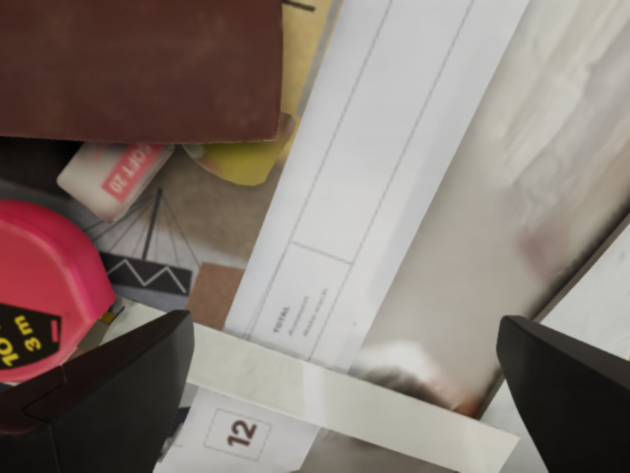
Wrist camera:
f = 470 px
Of the surface at (628, 67) and the surface at (507, 472), the shallower in depth is the surface at (628, 67).
From the lens, the silver metal ruler at (249, 371) is about 168 mm away.
Looking at the surface at (292, 90) and the surface at (457, 373), the one further back is the surface at (457, 373).
The surface at (543, 150) has a depth from the camera of 156 mm.
The surface at (234, 463) lies at roughly 184 mm from the camera.
The distance of the silver metal ruler at (249, 371) from the surface at (628, 67) is about 162 mm.
In camera coordinates, the surface at (535, 363) has a depth of 93 mm.
